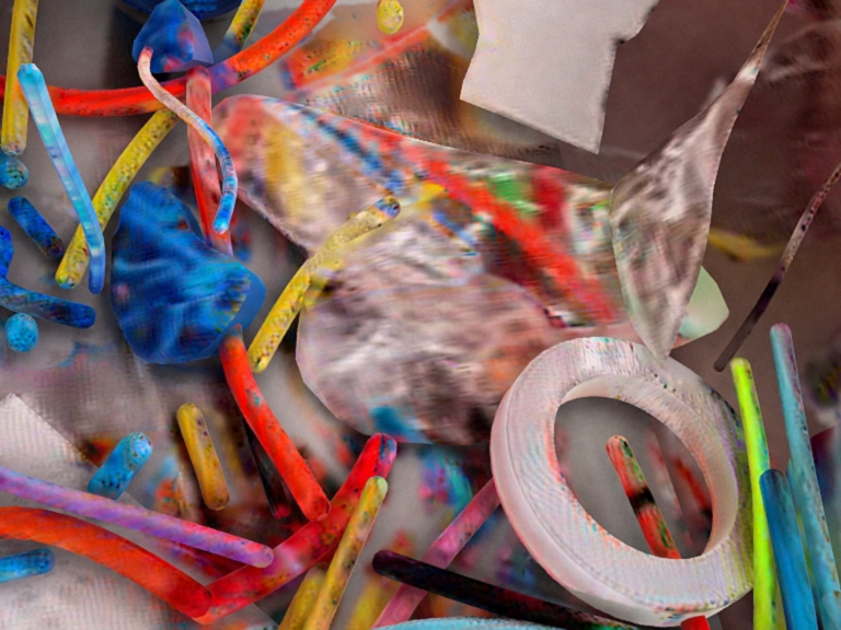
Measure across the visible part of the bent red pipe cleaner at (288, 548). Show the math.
Physical size ≈ 6.1 cm
Endpoints: (204, 624), (396, 453)
Size in pixels = √((396 − 204)² + (624 − 453)²) = 257 px
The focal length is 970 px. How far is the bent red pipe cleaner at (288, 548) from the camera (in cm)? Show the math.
Depth = focal length × physical size / size in pixels = 970 × 6.1 / 257 = 23.0 cm
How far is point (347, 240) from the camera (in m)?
0.27
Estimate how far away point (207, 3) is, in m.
0.29
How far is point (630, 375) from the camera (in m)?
0.27
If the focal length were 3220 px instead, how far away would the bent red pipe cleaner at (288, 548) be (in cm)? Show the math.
Depth = focal length × physical size / size in pixels = 3220 × 6.1 / 257 = 76.4 cm
